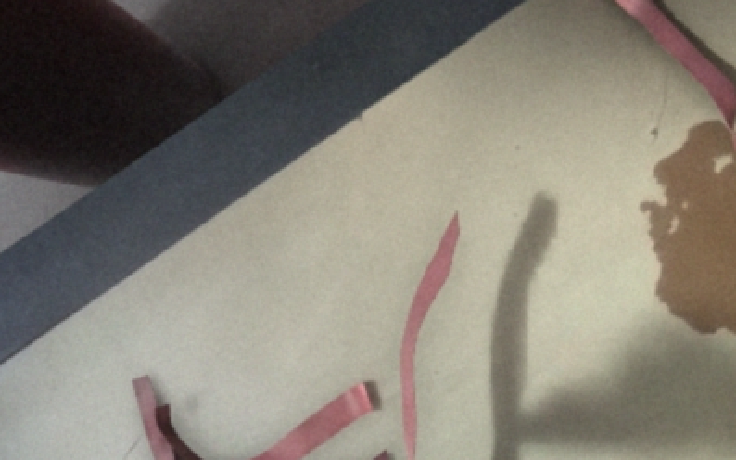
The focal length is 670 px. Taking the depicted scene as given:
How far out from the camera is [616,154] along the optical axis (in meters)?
0.261

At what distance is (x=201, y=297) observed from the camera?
28.3 centimetres

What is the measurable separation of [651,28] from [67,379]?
274 mm

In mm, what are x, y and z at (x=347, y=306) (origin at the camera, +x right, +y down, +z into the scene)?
(-8, 29, 274)

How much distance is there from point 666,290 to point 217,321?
177 millimetres

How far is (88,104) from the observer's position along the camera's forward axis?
1.245ft

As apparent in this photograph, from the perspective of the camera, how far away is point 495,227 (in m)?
0.267

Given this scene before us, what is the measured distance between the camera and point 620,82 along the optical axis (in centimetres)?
26.2

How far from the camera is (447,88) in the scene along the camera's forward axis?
0.272m

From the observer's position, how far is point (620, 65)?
0.262 meters

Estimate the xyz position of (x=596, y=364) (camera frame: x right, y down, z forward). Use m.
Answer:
(0.087, 0.050, 0.259)

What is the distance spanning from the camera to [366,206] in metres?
0.275

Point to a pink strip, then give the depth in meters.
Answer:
(419,303), 0.217 meters

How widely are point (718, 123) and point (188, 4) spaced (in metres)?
0.458

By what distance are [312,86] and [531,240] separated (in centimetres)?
11.1
